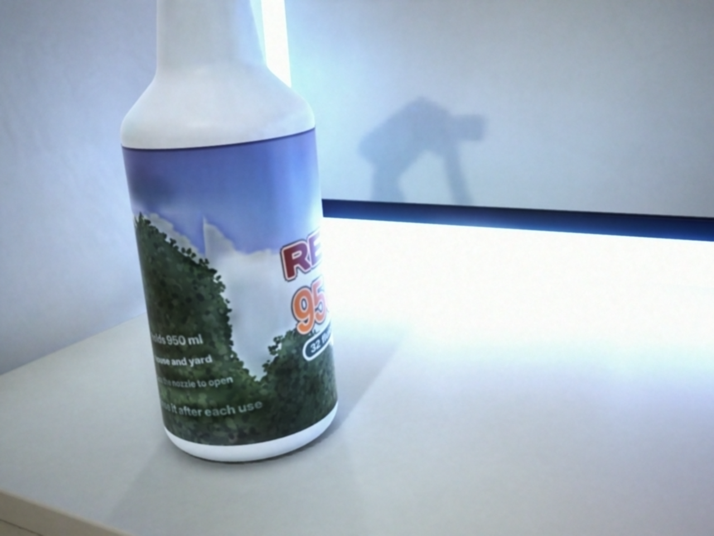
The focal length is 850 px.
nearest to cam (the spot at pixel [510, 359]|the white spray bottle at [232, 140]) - The white spray bottle at [232, 140]
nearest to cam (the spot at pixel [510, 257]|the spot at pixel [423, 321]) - The spot at pixel [423, 321]
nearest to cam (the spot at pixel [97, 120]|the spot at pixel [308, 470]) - The spot at pixel [308, 470]
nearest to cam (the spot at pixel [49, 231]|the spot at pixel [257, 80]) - The spot at pixel [257, 80]
